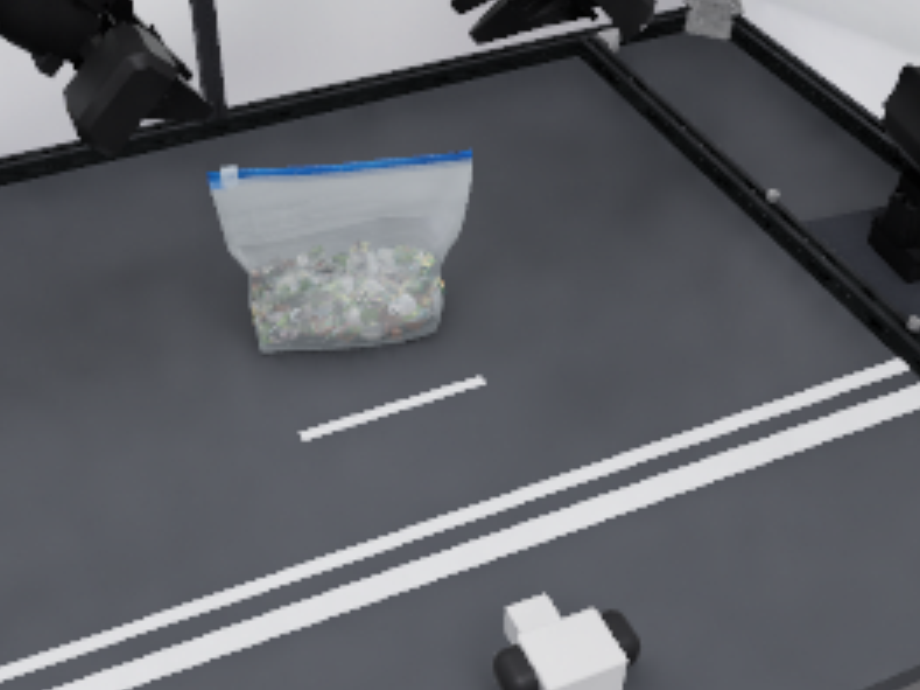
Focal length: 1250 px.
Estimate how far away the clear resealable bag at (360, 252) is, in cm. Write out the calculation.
Physical size ≈ 16.1 cm
Edges: (238, 260), (450, 247)
Apparent size = √((450 − 238)² + (260 − 247)²) = 212 px
Distance from the camera = focal length × physical size / apparent size = 1250 × 16.1 / 212 = 94.9 cm
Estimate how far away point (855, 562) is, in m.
0.82
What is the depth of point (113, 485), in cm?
88.6
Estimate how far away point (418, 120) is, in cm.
124.6
